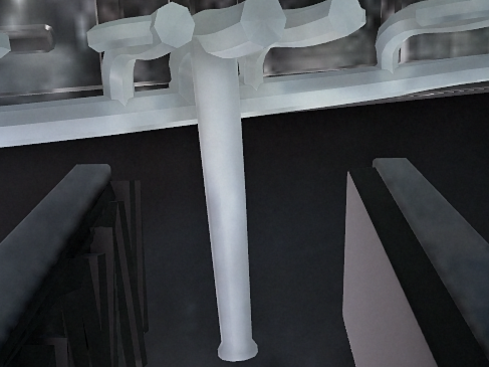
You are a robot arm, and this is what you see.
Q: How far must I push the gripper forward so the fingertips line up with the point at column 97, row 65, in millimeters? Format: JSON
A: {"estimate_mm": 17}
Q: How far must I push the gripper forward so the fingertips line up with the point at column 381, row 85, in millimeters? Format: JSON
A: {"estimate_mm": 30}
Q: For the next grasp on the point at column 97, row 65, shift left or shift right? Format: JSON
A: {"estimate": "left"}
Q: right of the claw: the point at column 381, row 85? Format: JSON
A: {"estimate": true}
